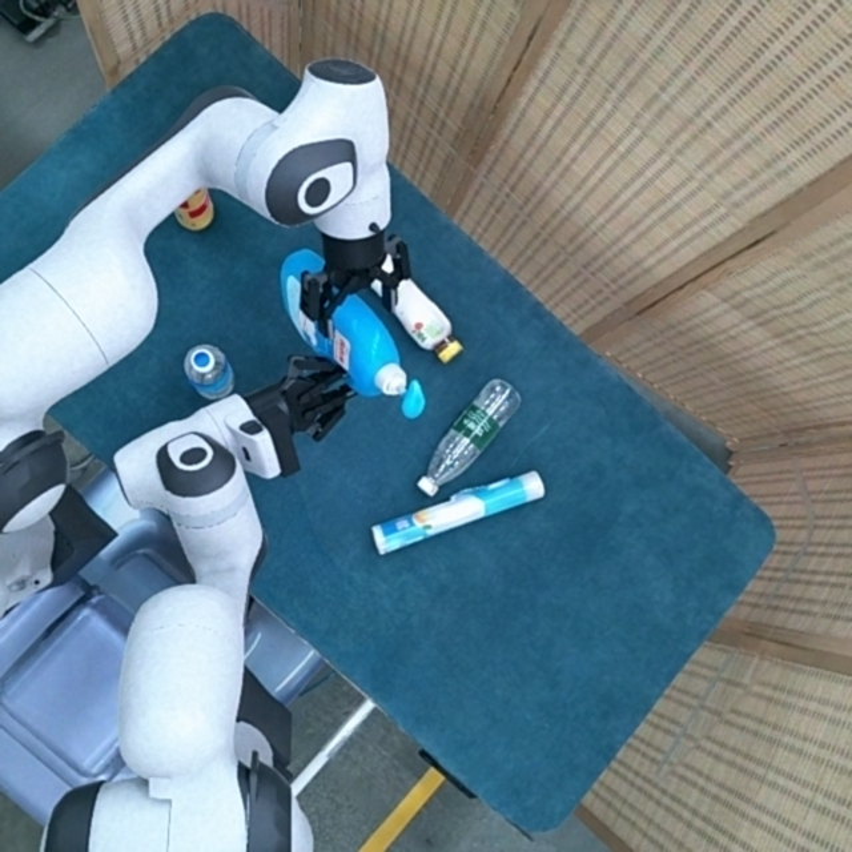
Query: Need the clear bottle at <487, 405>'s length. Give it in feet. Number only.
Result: 0.7
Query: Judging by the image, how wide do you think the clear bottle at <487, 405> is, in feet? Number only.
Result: 0.2
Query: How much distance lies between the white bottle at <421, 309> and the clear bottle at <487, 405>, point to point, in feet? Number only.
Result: 0.6
